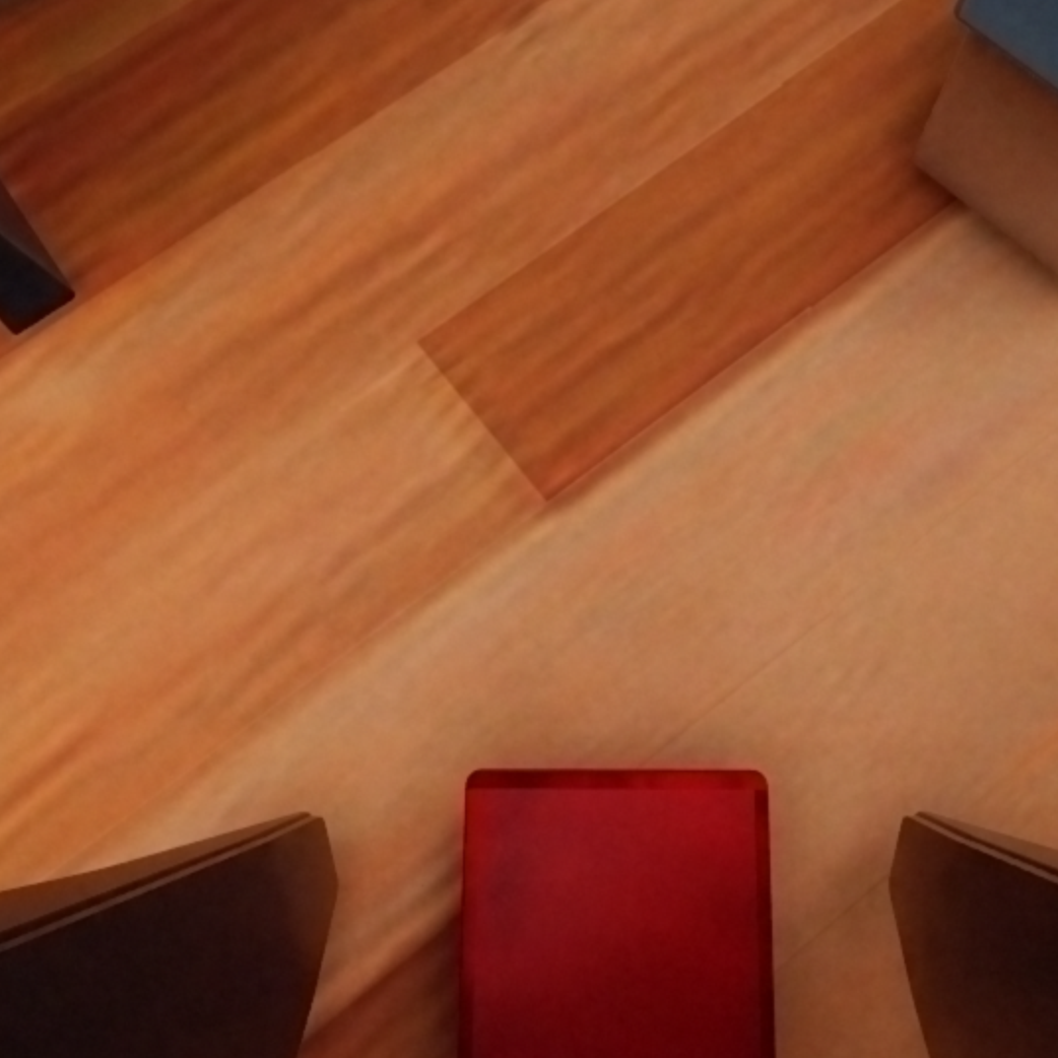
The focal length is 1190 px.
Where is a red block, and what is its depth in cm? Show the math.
Location: (556, 885)
Edges: (461, 935), (771, 935)
Size in the image = 771 − 461 = 310 px
True size ≈ 2.9 cm
Depth = focal length × true size / size in the image = 1190 × 2.9 / 310 = 11.1 cm
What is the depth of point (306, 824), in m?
0.114
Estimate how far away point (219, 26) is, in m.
0.166
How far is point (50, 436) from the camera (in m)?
0.151
